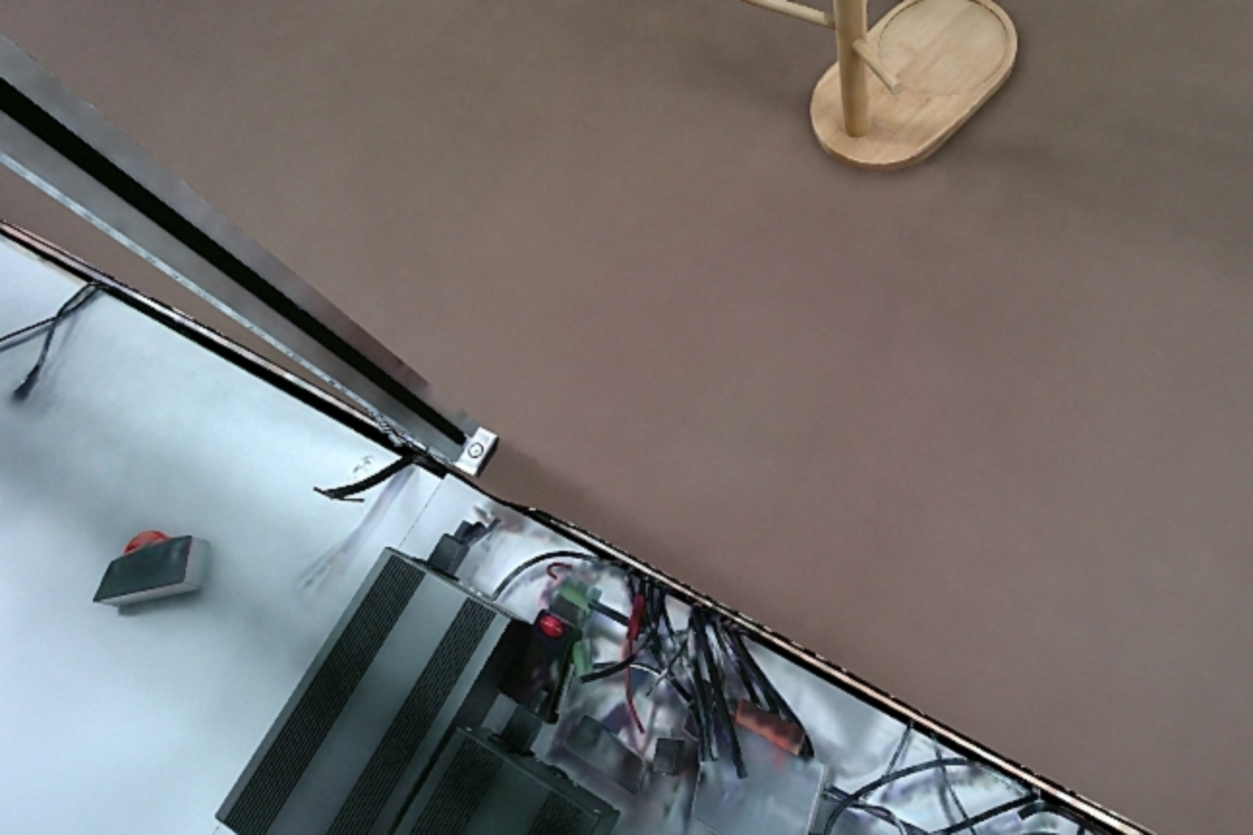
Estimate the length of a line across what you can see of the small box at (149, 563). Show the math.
True size ≈ 5.9 cm
Edge pixels: (143, 532), (157, 597)
Apparent size = √((157 − 143)² + (597 − 532)²) = 66 px
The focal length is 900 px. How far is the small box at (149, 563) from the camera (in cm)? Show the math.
Depth = focal length × true size ÷ apparent size = 900 × 5.9 ÷ 66 = 80.5 cm
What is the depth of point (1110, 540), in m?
0.678
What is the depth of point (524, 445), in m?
0.780
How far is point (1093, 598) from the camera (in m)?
0.665
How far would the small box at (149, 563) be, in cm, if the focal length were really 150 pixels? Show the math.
Depth = focal length × true size ÷ apparent size = 150 × 5.9 ÷ 66 = 13.4 cm
